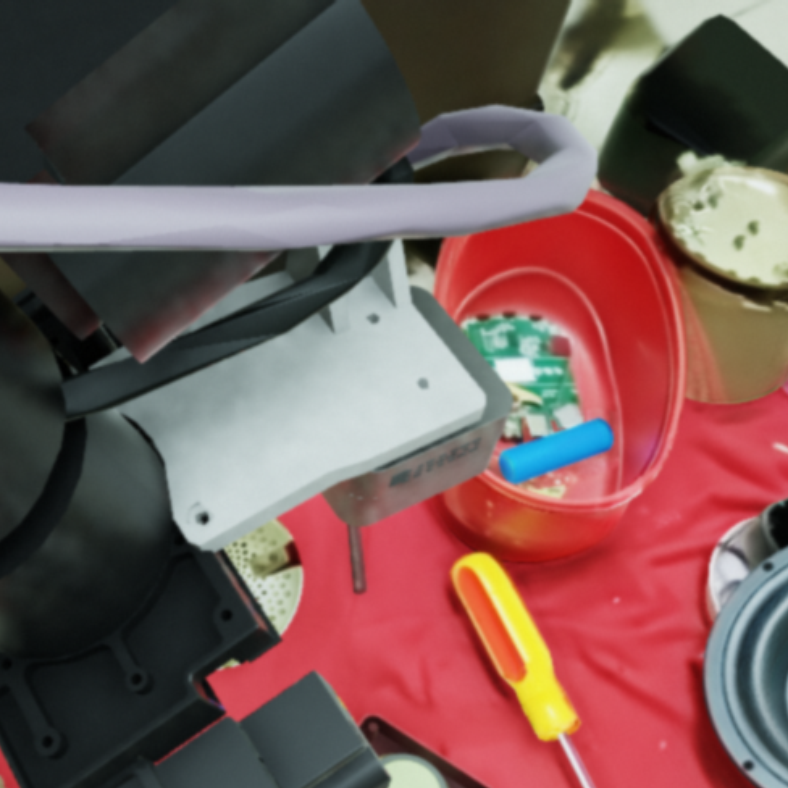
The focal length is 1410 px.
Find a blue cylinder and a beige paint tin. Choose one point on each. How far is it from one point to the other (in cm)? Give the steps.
Blue cylinder: pixel (533, 462), depth ≈ 68.8 cm
Beige paint tin: pixel (725, 251), depth ≈ 67.8 cm
Gap in the image plane ≈ 13.5 cm
Depth gap = 68.8 − 67.8 = 1.0 cm
Total distance = √(gap in the image plane² + depth gap²) = √(13.5² + 1.0²) = 13.5 cm
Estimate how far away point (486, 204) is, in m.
0.141
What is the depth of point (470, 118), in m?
0.238
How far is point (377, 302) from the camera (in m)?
0.309
